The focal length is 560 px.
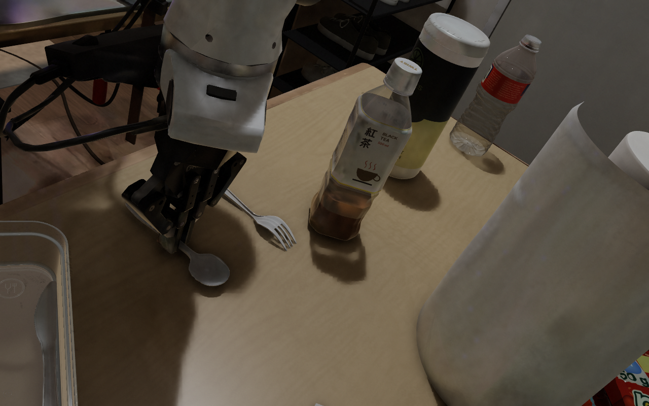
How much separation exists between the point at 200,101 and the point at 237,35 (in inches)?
2.02

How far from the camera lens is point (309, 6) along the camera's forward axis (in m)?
2.085

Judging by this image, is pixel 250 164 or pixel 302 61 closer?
pixel 250 164

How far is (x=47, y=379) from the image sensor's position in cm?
40.9

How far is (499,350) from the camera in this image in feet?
1.556

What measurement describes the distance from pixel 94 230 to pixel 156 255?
0.064 m

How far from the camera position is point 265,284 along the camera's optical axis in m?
0.564

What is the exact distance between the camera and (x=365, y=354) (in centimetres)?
54.1

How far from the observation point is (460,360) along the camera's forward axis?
508 millimetres

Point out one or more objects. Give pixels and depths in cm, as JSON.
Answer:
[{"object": "clear soda bottle", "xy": [491, 110], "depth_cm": 86.3}, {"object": "spoon", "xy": [219, 272], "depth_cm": 54.3}, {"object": "fork", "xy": [272, 222], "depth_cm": 61.6}]

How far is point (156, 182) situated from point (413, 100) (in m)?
0.379

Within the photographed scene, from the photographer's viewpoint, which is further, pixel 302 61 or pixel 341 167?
pixel 302 61

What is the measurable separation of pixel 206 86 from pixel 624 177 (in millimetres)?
286

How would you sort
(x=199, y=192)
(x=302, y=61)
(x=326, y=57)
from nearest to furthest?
(x=199, y=192) < (x=326, y=57) < (x=302, y=61)

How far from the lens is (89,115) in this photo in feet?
6.116

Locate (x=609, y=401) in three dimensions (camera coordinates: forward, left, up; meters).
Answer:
(0.594, -0.303, -0.211)

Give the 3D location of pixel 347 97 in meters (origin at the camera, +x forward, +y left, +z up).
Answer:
(0.922, -0.037, 0.174)

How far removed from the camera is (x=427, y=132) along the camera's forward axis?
0.738m
